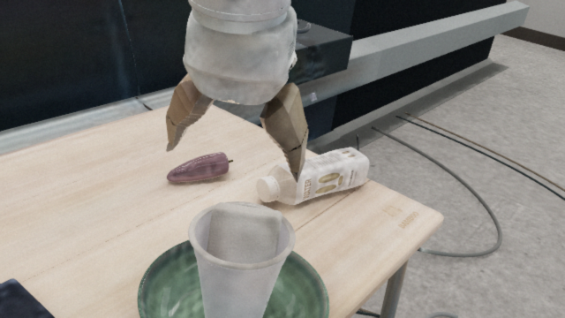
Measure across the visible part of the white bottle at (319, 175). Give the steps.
Real size ~ 6.4 cm
Endpoints: (314, 156), (325, 194)
Size in the image = sqrt((325 - 314)**2 + (194 - 156)**2) = 40 px
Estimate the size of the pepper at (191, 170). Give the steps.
Real size ~ 11.6 cm
Endpoints: (166, 177), (233, 160)
Size in the image = sqrt((233 - 166)**2 + (177 - 160)**2) = 69 px
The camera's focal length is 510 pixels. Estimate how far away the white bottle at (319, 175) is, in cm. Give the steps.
Depth = focal length * real size / size in the image = 510 * 6.4 / 40 = 81.6 cm
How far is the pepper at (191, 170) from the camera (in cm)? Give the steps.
Depth = focal length * real size / size in the image = 510 * 11.6 / 69 = 85.7 cm
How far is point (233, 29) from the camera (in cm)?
38.6
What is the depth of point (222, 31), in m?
0.388
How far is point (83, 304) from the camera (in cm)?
57.7
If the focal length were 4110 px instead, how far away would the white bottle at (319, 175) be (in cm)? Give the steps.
Depth = focal length * real size / size in the image = 4110 * 6.4 / 40 = 657.6 cm
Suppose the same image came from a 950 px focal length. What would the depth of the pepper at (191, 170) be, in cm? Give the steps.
Depth = focal length * real size / size in the image = 950 * 11.6 / 69 = 159.7 cm
